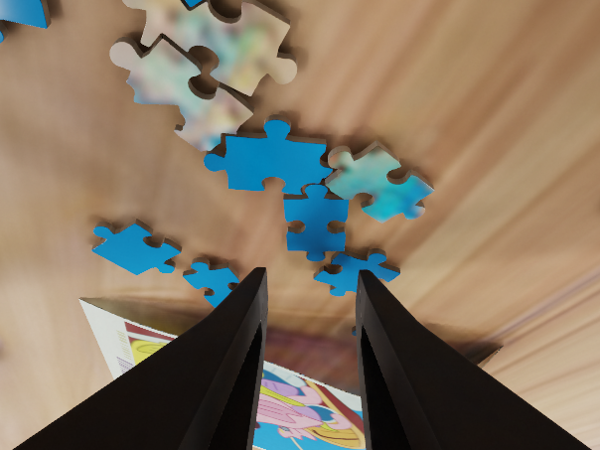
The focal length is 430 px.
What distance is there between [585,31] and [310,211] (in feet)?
0.201

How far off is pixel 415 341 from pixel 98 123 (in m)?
0.074

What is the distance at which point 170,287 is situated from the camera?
0.450 ft

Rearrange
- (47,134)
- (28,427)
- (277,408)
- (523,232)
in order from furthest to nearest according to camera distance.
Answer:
(28,427)
(277,408)
(523,232)
(47,134)

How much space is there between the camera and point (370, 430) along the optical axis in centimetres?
9.5

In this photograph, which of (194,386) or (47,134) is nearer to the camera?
(194,386)

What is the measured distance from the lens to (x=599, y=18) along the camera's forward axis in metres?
0.070

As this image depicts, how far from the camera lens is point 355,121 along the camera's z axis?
3.39 inches

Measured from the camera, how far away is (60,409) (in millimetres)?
243

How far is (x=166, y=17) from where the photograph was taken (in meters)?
0.068

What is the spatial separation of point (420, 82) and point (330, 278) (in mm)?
64

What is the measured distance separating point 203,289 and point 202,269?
16 millimetres

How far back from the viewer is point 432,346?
0.073 m

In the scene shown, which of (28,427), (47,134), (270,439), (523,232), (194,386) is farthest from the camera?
(28,427)

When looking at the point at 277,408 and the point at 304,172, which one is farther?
the point at 277,408

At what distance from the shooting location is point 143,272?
5.15 inches

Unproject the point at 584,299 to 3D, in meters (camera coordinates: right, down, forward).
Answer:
(0.088, 0.023, 0.136)

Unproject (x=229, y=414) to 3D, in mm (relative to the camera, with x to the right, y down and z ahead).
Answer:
(-16, 42, 97)

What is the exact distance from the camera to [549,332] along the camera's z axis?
153 mm

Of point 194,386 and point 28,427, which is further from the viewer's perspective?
point 28,427

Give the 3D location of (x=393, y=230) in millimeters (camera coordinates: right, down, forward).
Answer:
(24, 2, 112)
